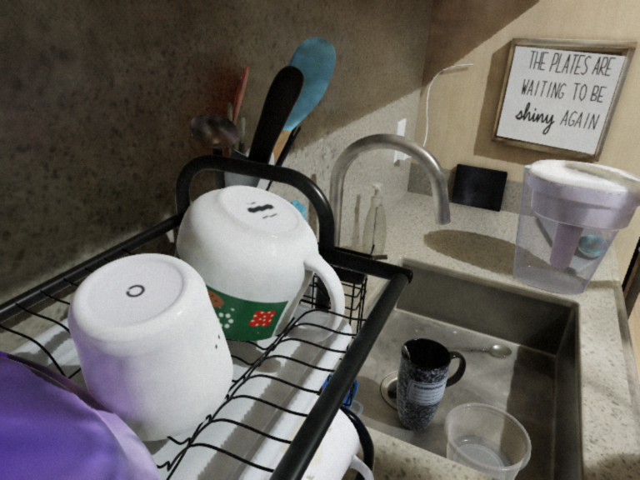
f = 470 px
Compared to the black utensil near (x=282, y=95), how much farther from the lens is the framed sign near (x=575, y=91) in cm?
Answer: 82.2cm
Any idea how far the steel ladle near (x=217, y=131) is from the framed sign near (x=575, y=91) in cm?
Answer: 110.6cm
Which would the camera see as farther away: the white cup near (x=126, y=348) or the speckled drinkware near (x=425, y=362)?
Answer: the speckled drinkware
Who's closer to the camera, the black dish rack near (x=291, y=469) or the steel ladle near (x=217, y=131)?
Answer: the black dish rack
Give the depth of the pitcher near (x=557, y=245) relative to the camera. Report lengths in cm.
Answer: 97.8cm
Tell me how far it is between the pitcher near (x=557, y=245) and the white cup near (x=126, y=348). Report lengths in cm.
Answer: 94.0cm
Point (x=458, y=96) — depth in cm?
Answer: 137.2cm
